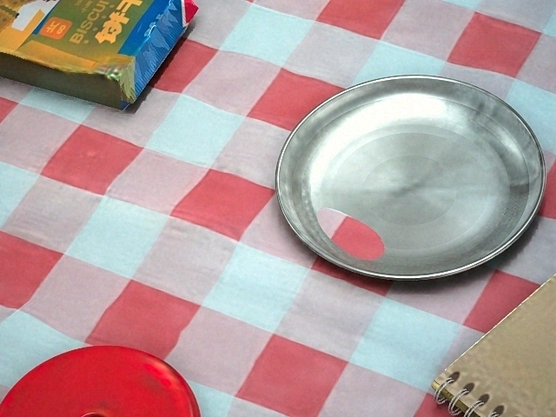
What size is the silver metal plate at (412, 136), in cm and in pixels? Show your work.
Real span ≈ 13.7 cm
Edge pixels: (275, 177), (546, 177)
Span in pixels = 546 - 275 = 271 px
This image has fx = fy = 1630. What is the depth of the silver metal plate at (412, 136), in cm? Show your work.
Distance from the camera = focal length * real span / span in pixels = 1630 * 13.7 / 271 = 82.4 cm
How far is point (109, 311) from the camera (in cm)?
79.9
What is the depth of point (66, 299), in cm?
80.7
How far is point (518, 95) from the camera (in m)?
0.870
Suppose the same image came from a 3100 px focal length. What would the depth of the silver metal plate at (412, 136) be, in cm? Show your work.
Distance from the camera = focal length * real span / span in pixels = 3100 * 13.7 / 271 = 156.7 cm
